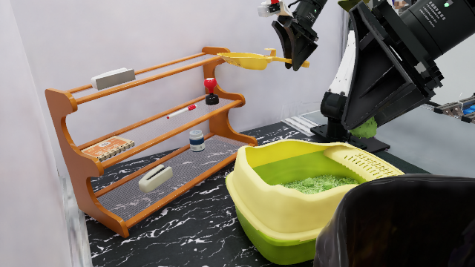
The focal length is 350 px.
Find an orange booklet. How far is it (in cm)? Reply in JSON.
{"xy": [116, 146], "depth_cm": 80.1}
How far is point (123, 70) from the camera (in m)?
0.843
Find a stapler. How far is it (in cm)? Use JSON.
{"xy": [150, 182], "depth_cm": 87.6}
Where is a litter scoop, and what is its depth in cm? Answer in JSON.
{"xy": [243, 59], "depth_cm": 77.3}
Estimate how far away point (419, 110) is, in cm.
130.9
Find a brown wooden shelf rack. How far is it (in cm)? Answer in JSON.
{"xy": [125, 211], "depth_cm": 81.4}
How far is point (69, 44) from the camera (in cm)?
94.4
